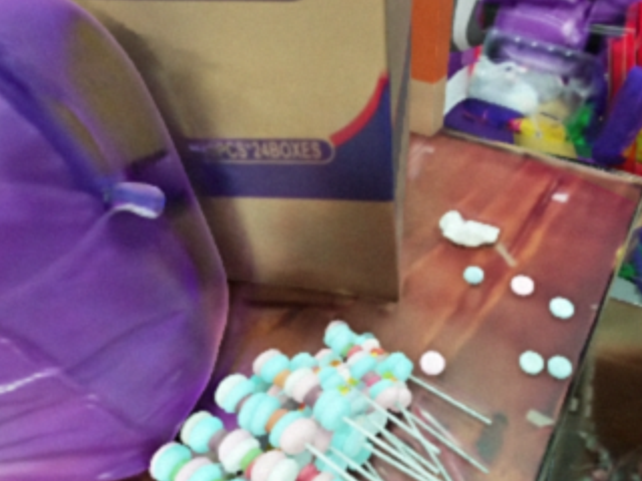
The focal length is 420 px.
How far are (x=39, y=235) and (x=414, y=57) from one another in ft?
1.981

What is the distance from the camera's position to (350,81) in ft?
1.081

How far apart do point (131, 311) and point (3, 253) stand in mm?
90

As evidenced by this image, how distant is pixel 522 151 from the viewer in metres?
0.680

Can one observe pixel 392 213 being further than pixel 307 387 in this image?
Yes

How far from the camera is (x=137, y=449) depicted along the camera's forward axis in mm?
357

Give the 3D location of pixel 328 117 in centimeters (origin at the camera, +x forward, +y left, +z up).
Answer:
(35.4, -0.8, 10.0)

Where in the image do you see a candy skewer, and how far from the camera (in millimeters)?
(201, 437), 324 millimeters

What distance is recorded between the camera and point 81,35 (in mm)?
264

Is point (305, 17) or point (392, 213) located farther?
point (392, 213)

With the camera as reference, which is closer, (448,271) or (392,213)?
(392,213)

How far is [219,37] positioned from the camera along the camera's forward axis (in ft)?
1.092

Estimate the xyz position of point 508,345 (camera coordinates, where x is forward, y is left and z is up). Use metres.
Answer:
(0.416, -0.200, -0.112)

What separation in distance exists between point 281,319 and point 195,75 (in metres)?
0.260

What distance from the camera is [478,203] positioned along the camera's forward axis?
0.594 metres

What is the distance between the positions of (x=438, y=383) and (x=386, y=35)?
311 millimetres

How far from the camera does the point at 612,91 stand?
1.068 m

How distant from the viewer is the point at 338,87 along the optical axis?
0.336 m
